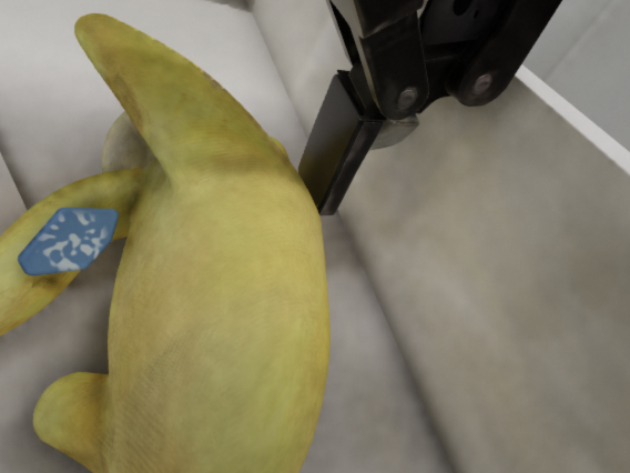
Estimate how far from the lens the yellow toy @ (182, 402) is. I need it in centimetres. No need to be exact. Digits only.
6
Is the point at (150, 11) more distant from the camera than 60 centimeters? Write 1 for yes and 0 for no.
0
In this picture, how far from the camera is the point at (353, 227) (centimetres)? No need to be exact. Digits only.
16
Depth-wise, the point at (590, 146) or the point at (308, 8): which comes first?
point at (590, 146)
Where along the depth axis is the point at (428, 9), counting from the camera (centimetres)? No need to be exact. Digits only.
7
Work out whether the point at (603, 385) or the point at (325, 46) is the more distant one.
point at (325, 46)
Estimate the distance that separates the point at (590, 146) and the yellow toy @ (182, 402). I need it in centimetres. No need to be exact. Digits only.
10
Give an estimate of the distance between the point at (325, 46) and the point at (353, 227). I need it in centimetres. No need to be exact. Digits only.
10
